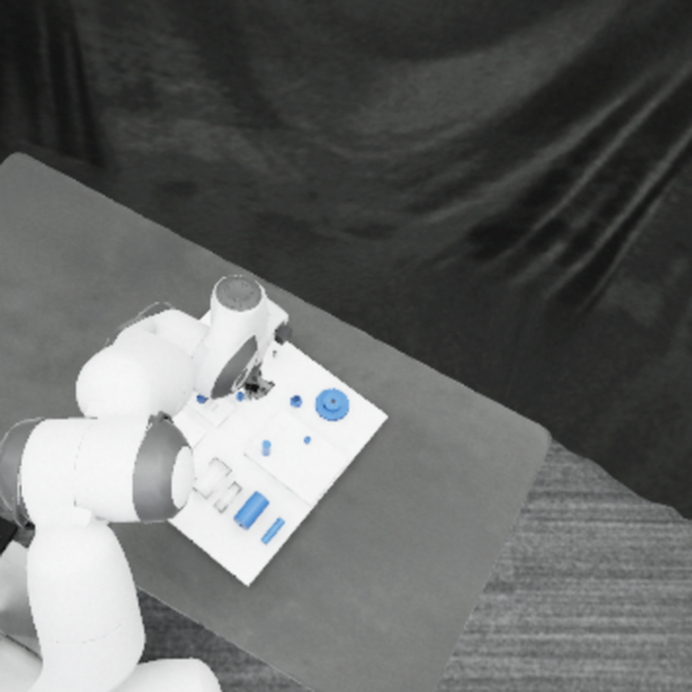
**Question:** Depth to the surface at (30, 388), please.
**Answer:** 1.80 metres

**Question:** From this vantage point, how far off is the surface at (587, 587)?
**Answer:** 2.49 metres

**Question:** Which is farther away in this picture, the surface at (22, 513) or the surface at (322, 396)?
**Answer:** the surface at (322, 396)

